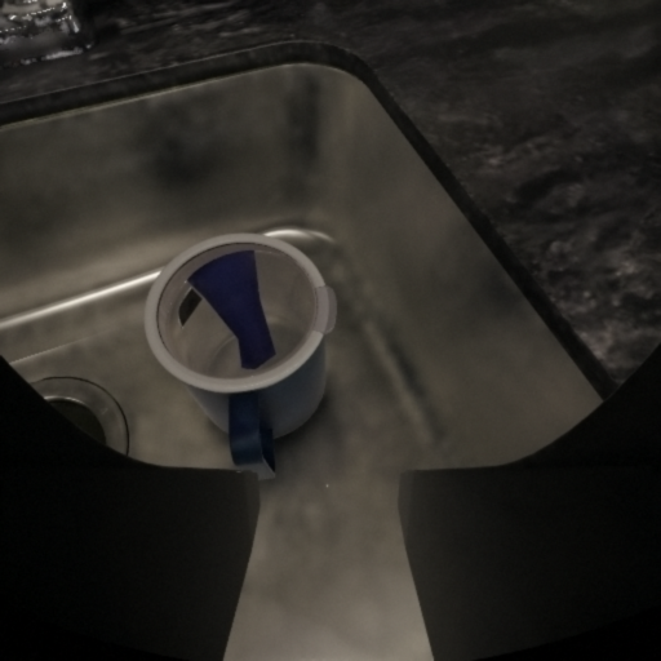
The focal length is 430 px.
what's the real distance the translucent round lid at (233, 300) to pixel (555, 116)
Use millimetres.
191 mm
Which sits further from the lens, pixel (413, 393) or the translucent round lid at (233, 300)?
pixel (413, 393)
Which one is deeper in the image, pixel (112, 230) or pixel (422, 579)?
pixel (112, 230)
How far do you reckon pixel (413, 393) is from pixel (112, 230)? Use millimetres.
237 mm
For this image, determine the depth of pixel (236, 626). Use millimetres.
240 mm
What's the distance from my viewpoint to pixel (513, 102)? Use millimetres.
227 mm
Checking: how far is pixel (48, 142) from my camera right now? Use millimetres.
243 mm
